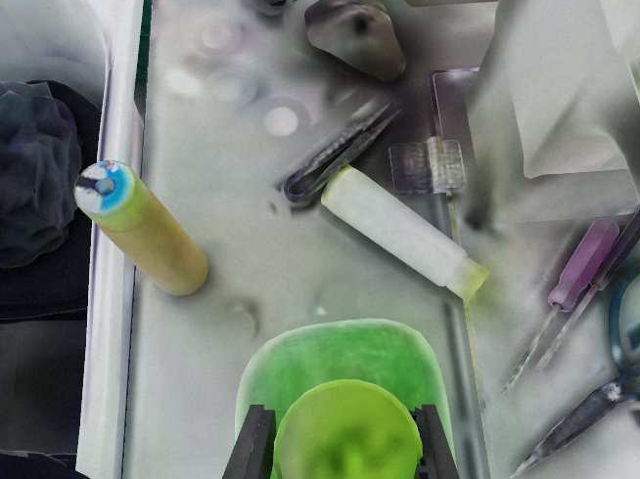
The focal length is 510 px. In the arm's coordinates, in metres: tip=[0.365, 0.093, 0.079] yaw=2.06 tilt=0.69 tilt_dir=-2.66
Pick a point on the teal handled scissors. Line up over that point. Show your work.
Teal handled scissors: pixel (561, 432)
Where the gripper would land: (343, 428)
Gap right in the picture ≈ 0.135 m
Gap up in the picture ≈ 0.005 m
Picture right, in the arm's axes = (cos(yaw), sin(yaw)) = (cos(2.06), sin(2.06)) = (-0.470, 0.883)
Picture up, in the arm's axes = (-sin(yaw), cos(yaw)) = (-0.883, -0.470)
Move = gap right · picture right + gap up · picture up = 0.135 · (-0.470, 0.883) + 0.005 · (-0.883, -0.470) = (-0.068, 0.117) m
Target = tip + move = (0.365, 0.093) + (-0.068, 0.117) = (0.297, 0.210) m
Length of the move = √((-0.068)² + 0.117²) = 0.135 m
Lined up already (within 0.02 m)? 0.135 ≥ 0.02, so no
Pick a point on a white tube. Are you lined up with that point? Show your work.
White tube: pixel (421, 242)
Where the gripper would land: (343, 428)
Gap right in the picture ≈ 0.049 m
Gap up in the picture ≈ 0.124 m
Picture right, in the arm's axes = (cos(yaw), sin(yaw)) = (cos(2.06), sin(2.06)) = (-0.470, 0.883)
Picture up, in the arm's axes = (-sin(yaw), cos(yaw)) = (-0.883, -0.470)
Move = gap right · picture right + gap up · picture up = 0.049 · (-0.470, 0.883) + 0.124 · (-0.883, -0.470) = (-0.133, -0.015) m
Target = tip + move = (0.365, 0.093) + (-0.133, -0.015) = (0.232, 0.078) m
Length of the move = √((-0.133)² + (-0.015)²) = 0.134 m
Lined up (within 0.02 m)? 0.134 ≥ 0.02, so no
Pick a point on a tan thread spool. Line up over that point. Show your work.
Tan thread spool: pixel (133, 212)
Where the gripper would land: (343, 428)
Gap right in the picture ≈ -0.104 m
Gap up in the picture ≈ 0.104 m
Picture right, in the arm's axes = (cos(yaw), sin(yaw)) = (cos(2.06), sin(2.06)) = (-0.470, 0.883)
Picture up, in the arm's axes = (-sin(yaw), cos(yaw)) = (-0.883, -0.470)
Move = gap right · picture right + gap up · picture up = -0.104 · (-0.470, 0.883) + 0.104 · (-0.883, -0.470) = (-0.043, -0.141) m
Target = tip + move = (0.365, 0.093) + (-0.043, -0.141) = (0.322, -0.048) m
Length of the move = √((-0.043)² + (-0.141)²) = 0.147 m
Lined up already (within 0.02 m)? 0.147 ≥ 0.02, so no
